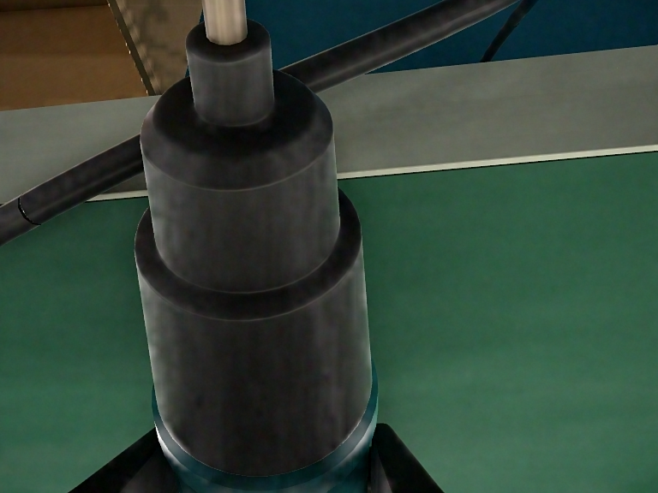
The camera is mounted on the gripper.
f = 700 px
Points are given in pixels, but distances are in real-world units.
The distance from point <291, 444> to point <146, 247> is 3 cm.
Relative to the camera, the electric screwdriver near <231, 396> sits at a depth of 9 cm.
Seen from the camera, point <128, 21> lies at a depth of 32 cm.
In camera coordinates, point <56, 87> has a depth of 39 cm.
Point <377, 353> appears at a camera distance of 14 cm.
